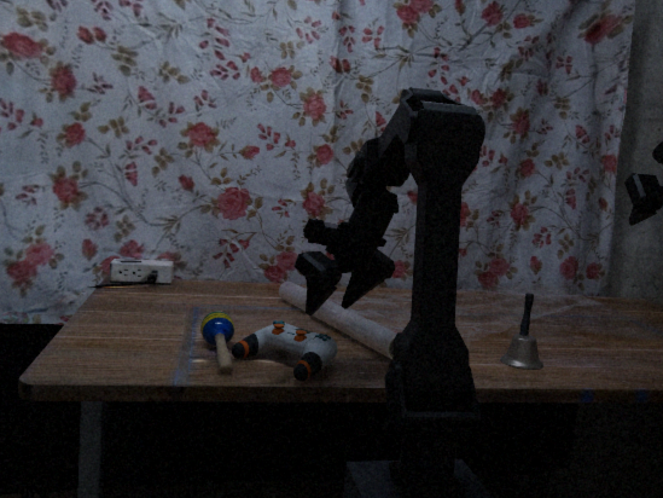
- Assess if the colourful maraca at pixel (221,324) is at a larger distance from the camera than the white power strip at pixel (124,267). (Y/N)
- N
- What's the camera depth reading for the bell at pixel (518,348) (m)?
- around 1.14 m
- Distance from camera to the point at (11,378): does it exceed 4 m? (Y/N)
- N
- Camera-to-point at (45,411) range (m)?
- around 1.64 m
